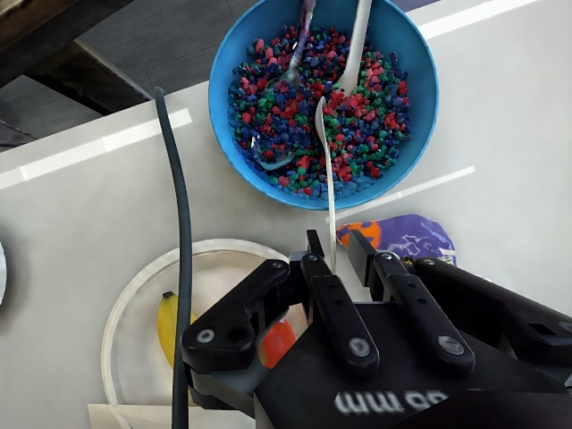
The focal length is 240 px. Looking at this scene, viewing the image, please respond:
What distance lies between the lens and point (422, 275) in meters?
0.12

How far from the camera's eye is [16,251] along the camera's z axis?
9.87 inches

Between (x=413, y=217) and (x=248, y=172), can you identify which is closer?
(x=248, y=172)

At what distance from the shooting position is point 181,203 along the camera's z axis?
0.18 meters

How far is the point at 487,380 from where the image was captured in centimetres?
6.4

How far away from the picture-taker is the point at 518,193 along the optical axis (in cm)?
25.0

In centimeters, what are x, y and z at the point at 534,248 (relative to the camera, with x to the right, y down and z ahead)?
(25.9, 3.6, 25.0)

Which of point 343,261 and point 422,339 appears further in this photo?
point 343,261

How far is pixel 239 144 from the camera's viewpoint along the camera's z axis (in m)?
0.21

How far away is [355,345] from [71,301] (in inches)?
12.16

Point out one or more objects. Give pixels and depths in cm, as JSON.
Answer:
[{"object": "white plastic spoon", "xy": [320, 124], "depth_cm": 18.5}, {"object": "transparent utensil", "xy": [299, 40], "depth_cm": 18.6}, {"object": "dark grey tube", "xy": [181, 390], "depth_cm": 13.1}]

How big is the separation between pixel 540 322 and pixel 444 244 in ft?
0.51

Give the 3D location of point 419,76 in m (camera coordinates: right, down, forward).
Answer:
(0.108, -0.112, 0.194)

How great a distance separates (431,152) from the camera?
0.25 m

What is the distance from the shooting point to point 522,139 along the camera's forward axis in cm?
25.1

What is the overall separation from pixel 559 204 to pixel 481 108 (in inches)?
5.05

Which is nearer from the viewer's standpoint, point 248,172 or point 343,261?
point 248,172

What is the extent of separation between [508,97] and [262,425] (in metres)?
0.35
